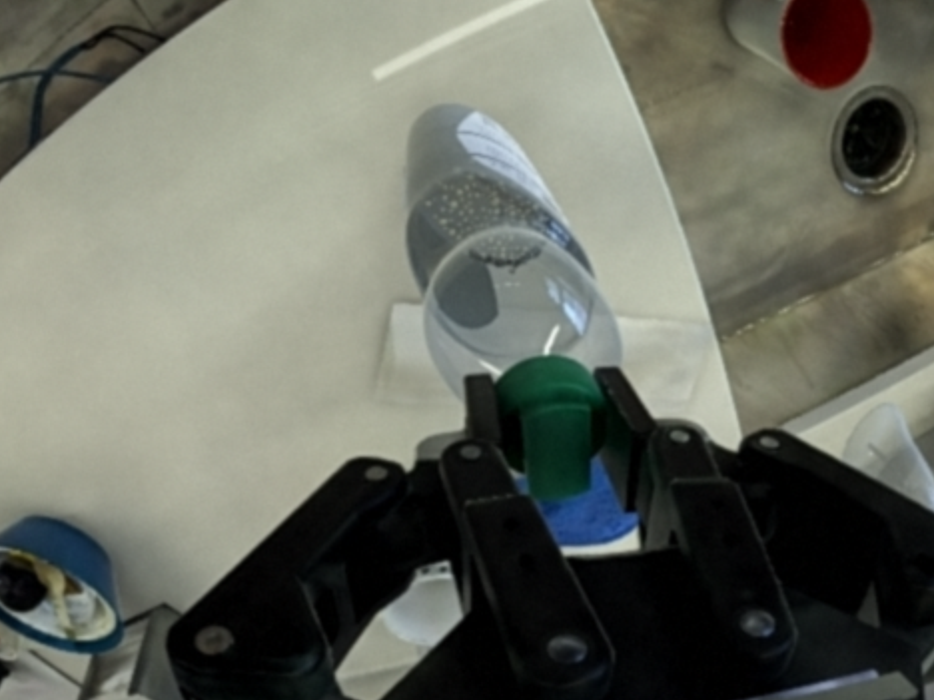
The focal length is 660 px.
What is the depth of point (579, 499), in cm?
47.3
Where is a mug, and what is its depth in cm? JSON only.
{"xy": [809, 14], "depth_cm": 43.3}
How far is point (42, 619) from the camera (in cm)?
58.1
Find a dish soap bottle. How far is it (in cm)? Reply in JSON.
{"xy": [505, 296], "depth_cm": 16.6}
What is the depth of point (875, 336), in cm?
52.6
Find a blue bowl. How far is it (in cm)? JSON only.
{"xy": [66, 539], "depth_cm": 53.3}
